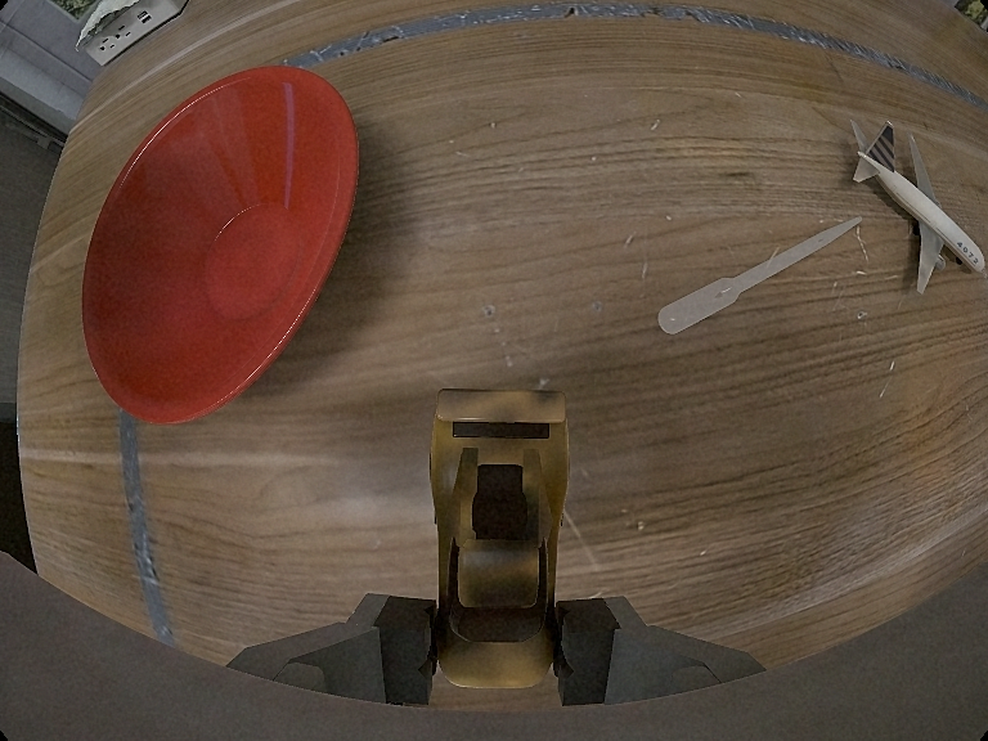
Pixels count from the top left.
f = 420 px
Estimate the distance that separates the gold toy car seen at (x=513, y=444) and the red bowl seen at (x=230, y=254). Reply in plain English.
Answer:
Just about 19.5 centimetres.
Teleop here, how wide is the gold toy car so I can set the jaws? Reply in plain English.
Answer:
Just about 2.2 centimetres.
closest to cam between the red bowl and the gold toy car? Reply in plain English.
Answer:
The gold toy car is closer.
